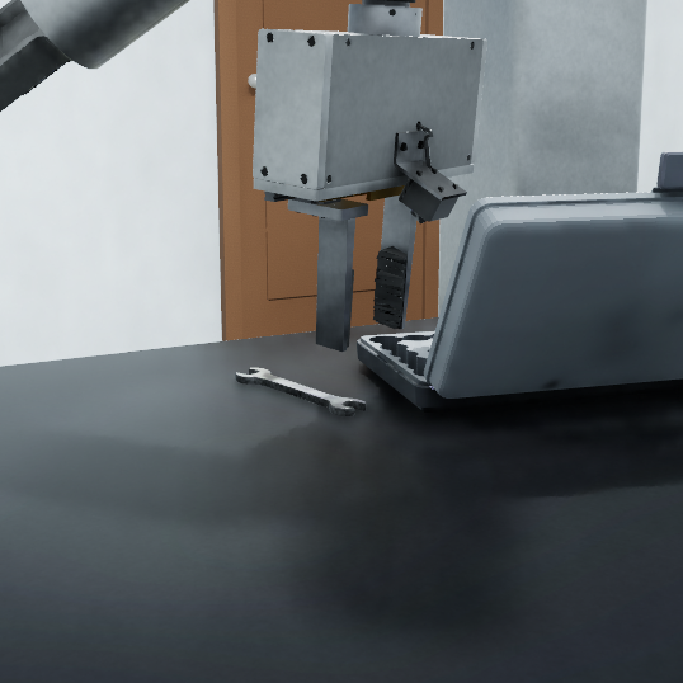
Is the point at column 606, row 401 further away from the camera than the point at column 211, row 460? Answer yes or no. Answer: yes
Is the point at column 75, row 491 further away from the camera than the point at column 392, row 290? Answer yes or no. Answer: no
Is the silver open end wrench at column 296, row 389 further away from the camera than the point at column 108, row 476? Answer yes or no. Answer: yes
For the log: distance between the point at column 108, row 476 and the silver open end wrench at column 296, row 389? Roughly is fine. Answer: approx. 0.16 m
